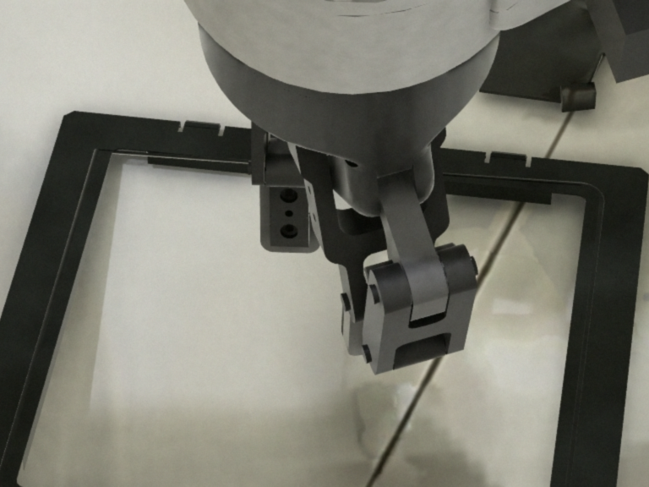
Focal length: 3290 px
1. Measure how far the spot at <409, 286> and the spot at <75, 289> are from each other. Measure in mm. Answer in JSON.
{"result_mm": 588}
2. Measure how far the spot at <40, 257> and the spot at <428, 82> are from each other. Measure in mm. Answer in JSON.
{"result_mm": 633}
3. Measure how far the spot at <284, 123> and the spot at <395, 205> are from each other. Measure in mm. Answer in JSON.
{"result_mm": 41}
4. Which is the far one, the spot at <40, 257> or the spot at <395, 205>? Answer in JSON.
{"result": "spot at <40, 257>"}
5. What depth does the camera see the spot at <284, 123> at, in mm? Answer in JSON.
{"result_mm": 791}
